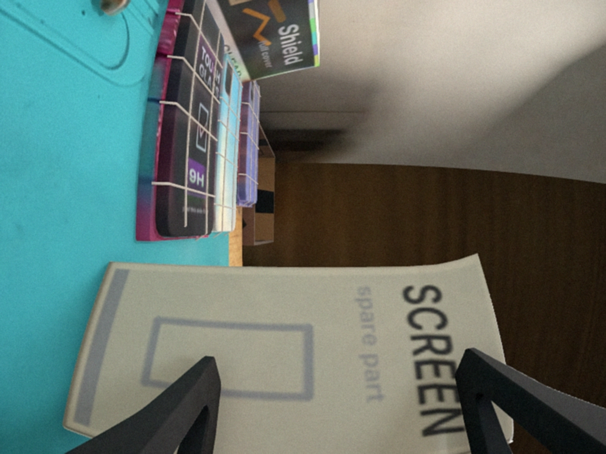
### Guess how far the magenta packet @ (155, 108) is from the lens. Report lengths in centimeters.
Maybe 14.8 cm.

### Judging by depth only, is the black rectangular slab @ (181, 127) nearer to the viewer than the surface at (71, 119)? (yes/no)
No

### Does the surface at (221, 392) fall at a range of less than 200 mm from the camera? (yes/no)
Yes

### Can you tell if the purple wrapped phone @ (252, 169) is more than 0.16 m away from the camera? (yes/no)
Yes

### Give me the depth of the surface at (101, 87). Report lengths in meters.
About 0.107 m.

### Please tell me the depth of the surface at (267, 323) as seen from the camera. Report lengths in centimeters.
10.5 cm from the camera.

